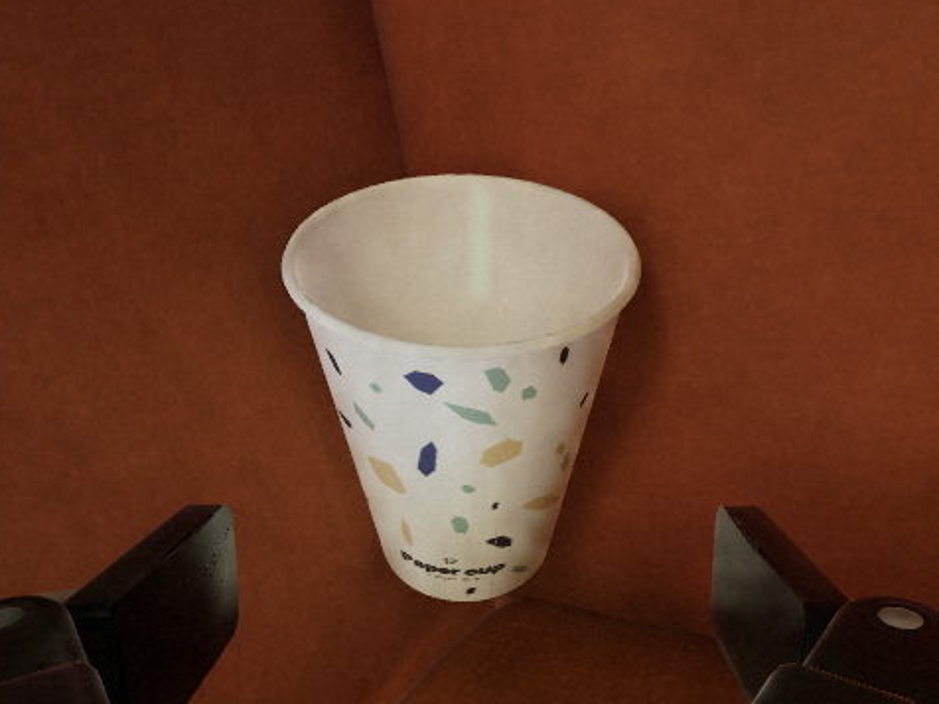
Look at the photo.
Please check if the white patterned paper cup's width goes beyond 2 inches. -> yes
What is the length of the white patterned paper cup at its widest or tallest, whichever is longer? -> 4.3 inches
Depth of the white patterned paper cup from the viewer? -> 9.3 inches
